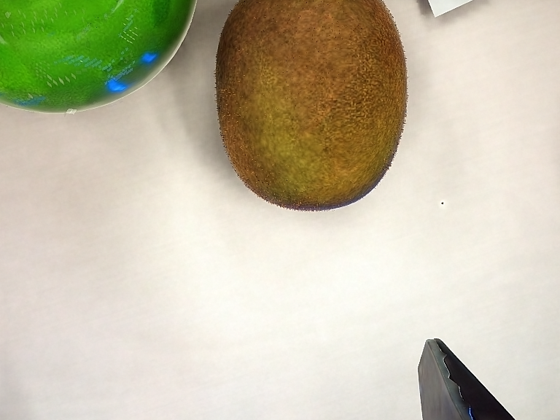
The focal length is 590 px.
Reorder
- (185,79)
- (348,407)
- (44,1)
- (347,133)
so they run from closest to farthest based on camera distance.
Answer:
1. (44,1)
2. (347,133)
3. (185,79)
4. (348,407)

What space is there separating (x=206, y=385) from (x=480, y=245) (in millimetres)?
117

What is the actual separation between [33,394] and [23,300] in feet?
0.121

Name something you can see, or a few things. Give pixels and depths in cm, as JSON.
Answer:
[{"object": "brown kiwi", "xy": [305, 144], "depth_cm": 16.0}]

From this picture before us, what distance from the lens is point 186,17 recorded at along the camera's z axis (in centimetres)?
15.8

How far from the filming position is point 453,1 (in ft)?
0.669

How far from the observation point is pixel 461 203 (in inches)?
8.66

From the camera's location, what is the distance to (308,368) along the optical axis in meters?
0.226

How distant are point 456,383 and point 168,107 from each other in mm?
148

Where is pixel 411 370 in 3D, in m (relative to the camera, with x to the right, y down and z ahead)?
(0.051, 0.062, 0.229)

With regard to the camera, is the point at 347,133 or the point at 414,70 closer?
the point at 347,133

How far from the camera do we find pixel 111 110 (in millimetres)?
207

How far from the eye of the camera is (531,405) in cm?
23.4

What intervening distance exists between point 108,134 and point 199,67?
0.131 ft

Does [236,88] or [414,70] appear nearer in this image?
[236,88]

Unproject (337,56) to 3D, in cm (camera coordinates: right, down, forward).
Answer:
(1.5, -4.1, 15.7)

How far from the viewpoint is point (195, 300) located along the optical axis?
0.219 m

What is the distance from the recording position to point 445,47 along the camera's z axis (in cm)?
21.1
